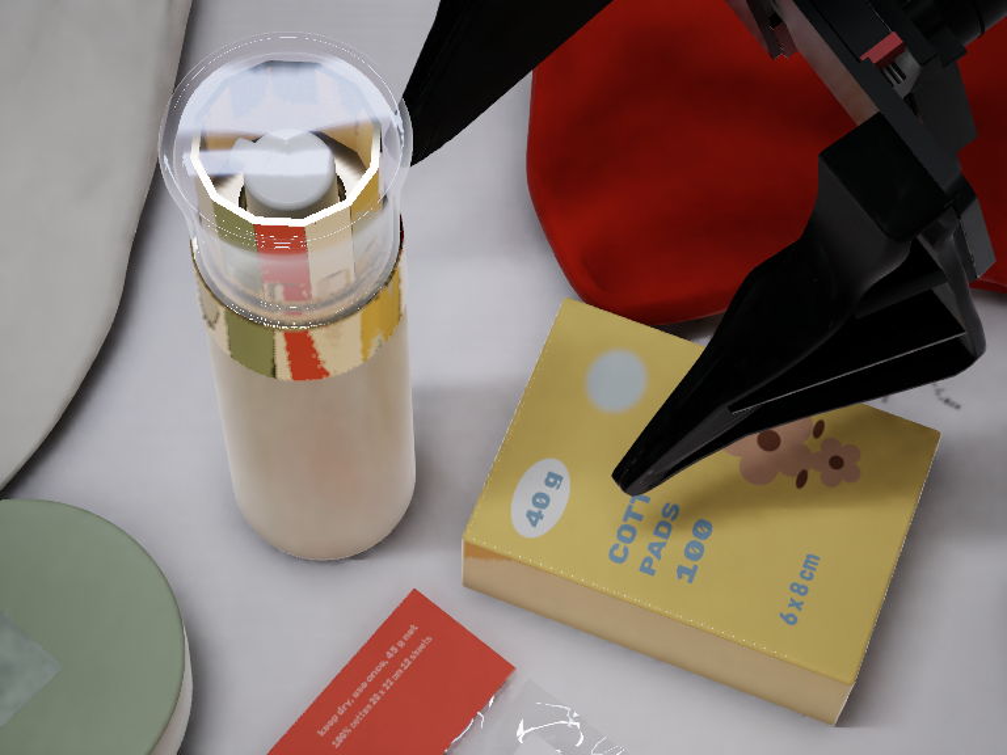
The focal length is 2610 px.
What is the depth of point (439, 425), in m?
0.627
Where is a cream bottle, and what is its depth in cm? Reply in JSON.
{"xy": [276, 389], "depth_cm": 52.3}
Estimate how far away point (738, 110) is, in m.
0.645
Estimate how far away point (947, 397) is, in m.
0.632
